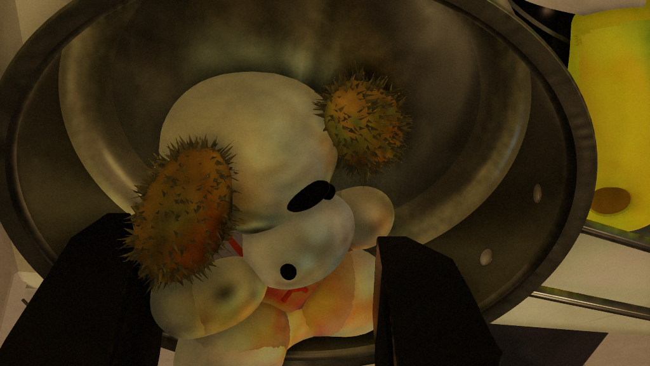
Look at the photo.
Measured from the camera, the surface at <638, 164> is 131 millimetres away.
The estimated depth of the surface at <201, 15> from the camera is 121 millimetres.
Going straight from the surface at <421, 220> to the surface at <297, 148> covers 55 millimetres.
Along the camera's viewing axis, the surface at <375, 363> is 125 millimetres out.
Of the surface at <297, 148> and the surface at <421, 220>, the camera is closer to the surface at <297, 148>.
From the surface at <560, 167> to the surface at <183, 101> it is 64 millimetres.
